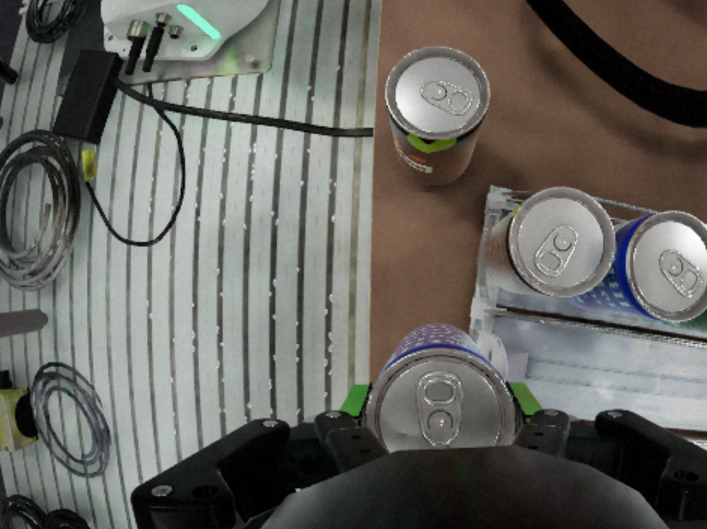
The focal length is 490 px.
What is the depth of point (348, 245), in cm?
48.2
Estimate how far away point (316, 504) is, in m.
0.053
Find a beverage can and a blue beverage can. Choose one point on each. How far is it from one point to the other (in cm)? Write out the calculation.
Beverage can: at (533, 256), depth ≈ 22.4 cm
Blue beverage can: at (680, 257), depth ≈ 20.7 cm
Difference across the image ≈ 6.9 cm
Depth difference = 22.4 - 20.7 = 1.7 cm
Distance = sqrt(difference across the image^2 + depth difference^2) = sqrt(6.9^2 + 1.7^2) = 7.1 cm
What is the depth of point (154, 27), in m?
0.391
